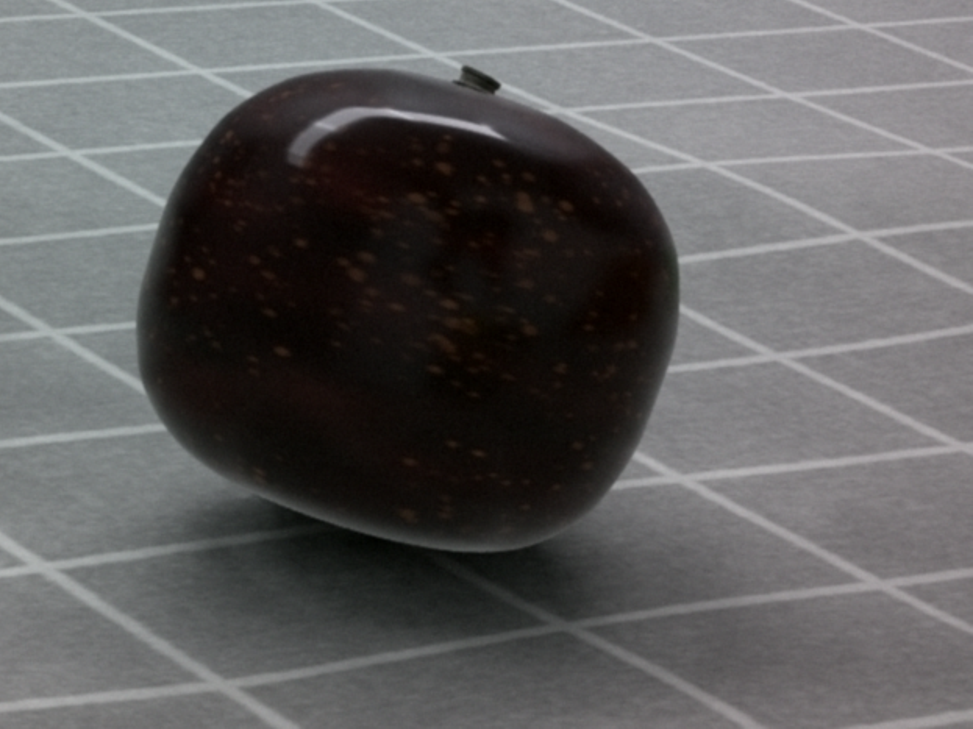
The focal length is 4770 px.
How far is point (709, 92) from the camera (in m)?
0.799
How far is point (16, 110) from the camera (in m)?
0.747
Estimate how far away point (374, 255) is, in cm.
53.3
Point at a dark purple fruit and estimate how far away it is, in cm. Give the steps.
Pixel: (378, 292)
Edge pixels: (162, 215), (663, 382)
Size in the image = sqrt((663 - 162)^2 + (382 - 215)^2) = 528 px
Real size ≈ 6.1 cm
Depth = focal length * real size / size in the image = 4770 * 6.1 / 528 = 55.1 cm
